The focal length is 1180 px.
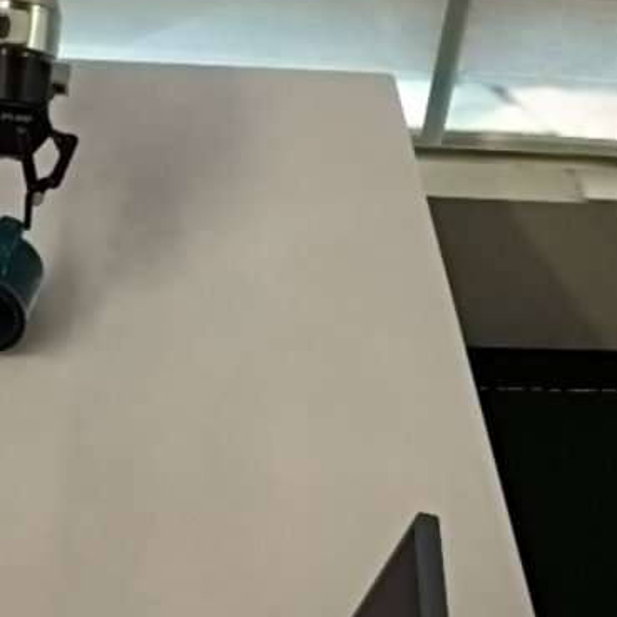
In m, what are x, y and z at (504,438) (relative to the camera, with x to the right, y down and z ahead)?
(0.395, 0.262, 2.394)

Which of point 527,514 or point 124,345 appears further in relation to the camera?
point 527,514

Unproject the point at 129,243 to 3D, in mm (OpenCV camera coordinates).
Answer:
(-214, -78, 1413)

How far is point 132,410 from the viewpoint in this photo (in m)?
1.22

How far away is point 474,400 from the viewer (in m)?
1.28

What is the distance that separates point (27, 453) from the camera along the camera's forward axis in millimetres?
1160

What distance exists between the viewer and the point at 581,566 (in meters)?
2.18

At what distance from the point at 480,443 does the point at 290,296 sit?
289mm

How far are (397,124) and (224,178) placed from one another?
287mm

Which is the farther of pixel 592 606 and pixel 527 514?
pixel 527 514

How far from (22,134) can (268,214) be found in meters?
0.37

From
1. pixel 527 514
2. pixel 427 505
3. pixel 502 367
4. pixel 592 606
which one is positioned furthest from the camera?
pixel 502 367

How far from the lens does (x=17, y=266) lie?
1.23 metres

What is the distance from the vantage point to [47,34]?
120.0cm

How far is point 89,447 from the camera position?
1.18m

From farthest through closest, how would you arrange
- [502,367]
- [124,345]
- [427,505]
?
[502,367], [124,345], [427,505]

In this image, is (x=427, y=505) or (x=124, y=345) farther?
(x=124, y=345)

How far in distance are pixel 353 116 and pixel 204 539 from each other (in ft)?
2.51

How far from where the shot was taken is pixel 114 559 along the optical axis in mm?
1082

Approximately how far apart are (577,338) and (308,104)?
98.1 cm

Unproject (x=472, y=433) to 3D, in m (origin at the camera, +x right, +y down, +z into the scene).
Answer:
(0.172, 0.131, 1.243)

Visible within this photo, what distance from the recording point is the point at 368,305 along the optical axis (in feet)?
4.52

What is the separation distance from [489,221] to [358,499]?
3.678 feet
